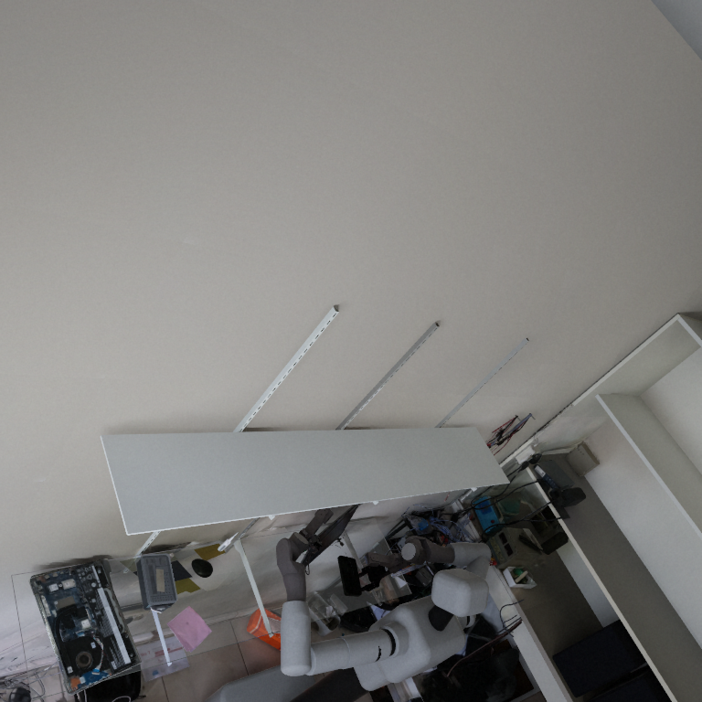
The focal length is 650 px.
Depth to the laptop bottom case at (67, 611), please.
About 1.81 m.
Depth to the pink cleaning cloth at (189, 639), please.
About 1.99 m.
Depth to the surface at (515, 518), please.
About 3.40 m.
Depth to the surface at (599, 598), please.
About 3.24 m.
Depth to the clear plastic container at (161, 575), please.
About 2.02 m.
Depth to the surface at (102, 55), please.
About 0.86 m.
